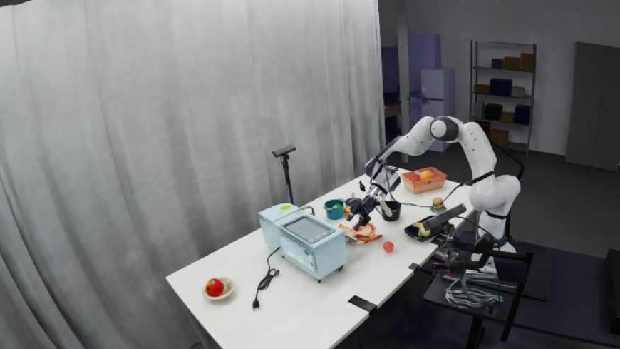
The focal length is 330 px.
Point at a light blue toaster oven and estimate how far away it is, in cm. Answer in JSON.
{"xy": [339, 245], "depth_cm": 142.8}
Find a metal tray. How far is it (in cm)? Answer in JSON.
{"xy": [310, 230], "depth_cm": 146.1}
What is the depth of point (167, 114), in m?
1.533
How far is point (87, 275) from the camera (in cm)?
128.1
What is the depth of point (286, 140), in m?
2.002
